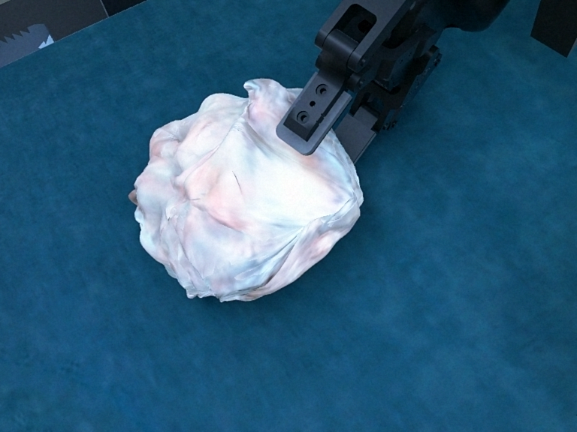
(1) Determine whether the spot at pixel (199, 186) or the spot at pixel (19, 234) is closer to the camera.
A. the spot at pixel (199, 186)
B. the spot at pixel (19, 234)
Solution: A
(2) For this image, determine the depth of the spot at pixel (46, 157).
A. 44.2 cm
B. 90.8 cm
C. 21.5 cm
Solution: A
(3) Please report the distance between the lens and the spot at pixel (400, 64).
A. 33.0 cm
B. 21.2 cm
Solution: A
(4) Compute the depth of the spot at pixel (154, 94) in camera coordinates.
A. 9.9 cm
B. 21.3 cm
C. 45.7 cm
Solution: C
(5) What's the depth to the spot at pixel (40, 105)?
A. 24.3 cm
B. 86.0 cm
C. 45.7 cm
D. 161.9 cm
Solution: C
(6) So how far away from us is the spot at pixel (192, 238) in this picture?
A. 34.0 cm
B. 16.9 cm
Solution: A
